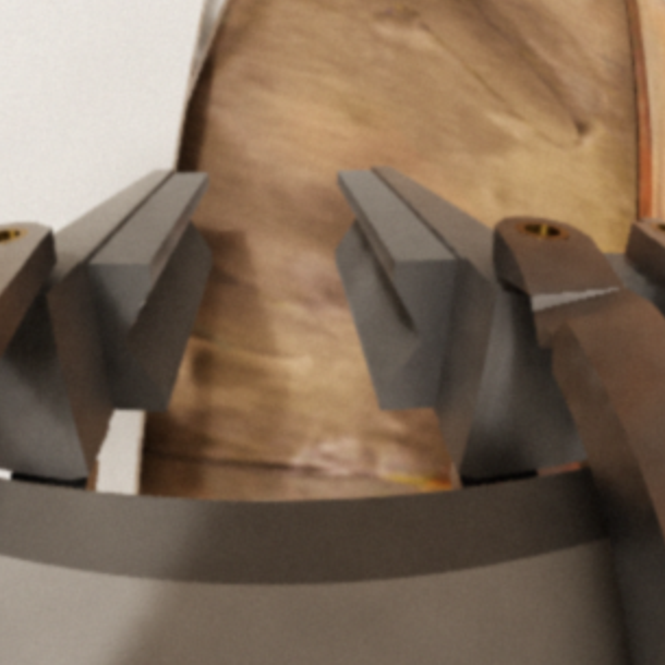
- The spot at pixel (406, 236) or the spot at pixel (31, 53), farther from camera?
- The spot at pixel (31, 53).
- How far off is the spot at pixel (563, 626) from whoever took this picture?
- 18 mm.
- How distant is the spot at pixel (406, 236) from the spot at pixel (31, 53)?
- 122 mm.
- The spot at pixel (179, 323) from the spot at pixel (554, 216), distance?
- 111 mm.
- Next: depth of the spot at pixel (25, 188) minus depth of the spot at pixel (179, 323).
- 28 mm.
- Please report the distance between the lens and the spot at pixel (419, 644).
- 17 mm.
- Tell me the distance from the viewpoint to the spot at pixel (554, 216).
- 137 mm.
